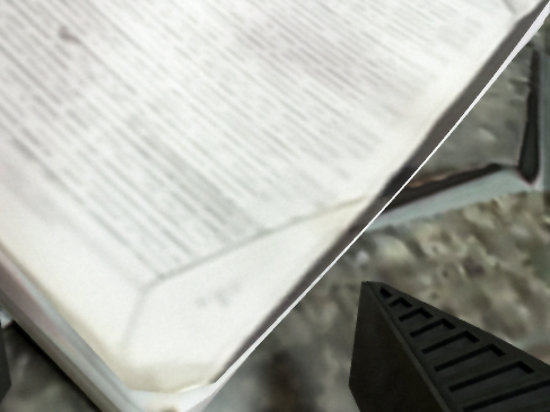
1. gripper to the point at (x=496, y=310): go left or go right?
I'd say right.
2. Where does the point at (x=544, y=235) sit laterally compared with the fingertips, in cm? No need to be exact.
Just about 13 cm to the right.
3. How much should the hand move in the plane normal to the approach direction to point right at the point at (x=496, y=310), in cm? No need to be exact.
It's 10 cm to the right and 2 cm down in the gripper's frame.
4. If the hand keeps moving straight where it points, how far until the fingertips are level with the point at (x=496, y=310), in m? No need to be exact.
Around 0.04 m to go.
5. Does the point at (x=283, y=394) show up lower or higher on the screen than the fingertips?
In the picture, the point at (x=283, y=394) appears lower than the fingertips.
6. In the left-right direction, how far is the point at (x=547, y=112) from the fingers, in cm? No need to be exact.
15 cm to the right, roughly.
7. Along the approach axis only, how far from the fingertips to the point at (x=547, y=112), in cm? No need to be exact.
11 cm along the approach axis.
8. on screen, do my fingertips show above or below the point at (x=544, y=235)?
In the photo, the fingertips are below the point at (x=544, y=235).
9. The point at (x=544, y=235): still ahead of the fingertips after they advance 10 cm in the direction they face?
no
